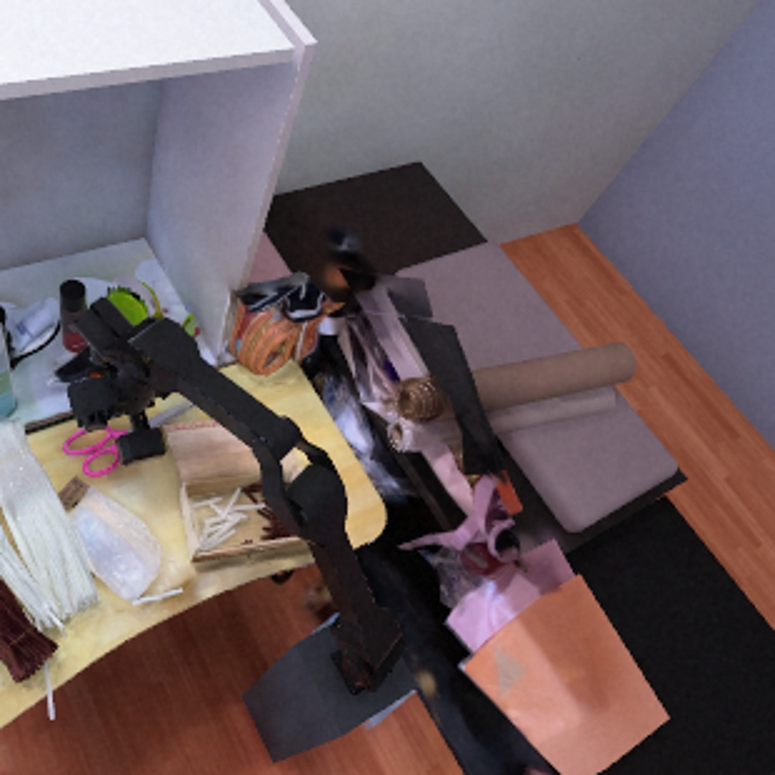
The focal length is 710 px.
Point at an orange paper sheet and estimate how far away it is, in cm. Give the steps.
Pixel: (593, 723)
Opposite edges: (515, 615), (624, 752)
Apparent span = √((624 - 515)² + (752 - 615)²) = 175 px
Actual span ≈ 26.3 cm
Distance = focal length × actual span / apparent span = 710 × 26.3 / 175 = 106.7 cm
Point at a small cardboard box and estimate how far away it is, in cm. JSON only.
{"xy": [206, 468], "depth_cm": 111.2}
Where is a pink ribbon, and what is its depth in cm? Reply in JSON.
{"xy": [488, 493], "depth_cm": 105.8}
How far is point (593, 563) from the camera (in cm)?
129.0
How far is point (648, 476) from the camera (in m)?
1.26
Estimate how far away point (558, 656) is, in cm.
111.8
